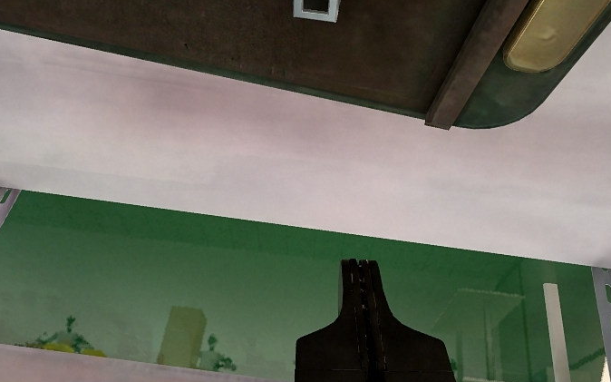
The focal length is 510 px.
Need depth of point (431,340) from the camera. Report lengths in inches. 4.5 in
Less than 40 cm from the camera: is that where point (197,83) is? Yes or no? no
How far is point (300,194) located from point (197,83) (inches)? 8.9 in
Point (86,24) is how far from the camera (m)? 0.373 m
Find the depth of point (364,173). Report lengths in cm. 66.0 cm
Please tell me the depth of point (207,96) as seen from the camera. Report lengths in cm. 58.6 cm
